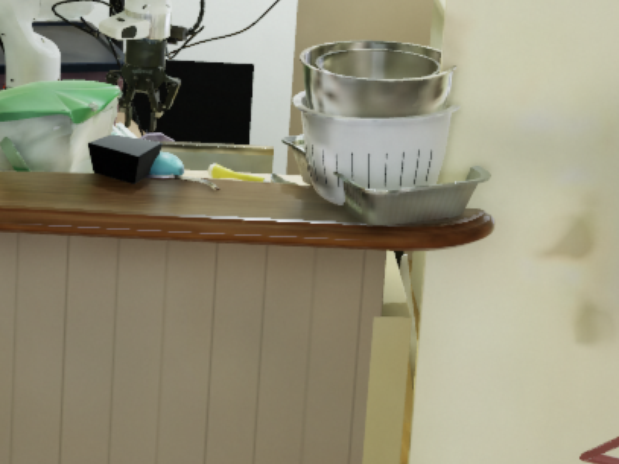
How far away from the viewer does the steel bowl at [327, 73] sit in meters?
4.11
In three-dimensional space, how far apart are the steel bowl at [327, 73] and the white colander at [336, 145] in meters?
0.11
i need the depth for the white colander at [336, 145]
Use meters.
4.13
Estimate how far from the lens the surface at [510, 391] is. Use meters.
4.35
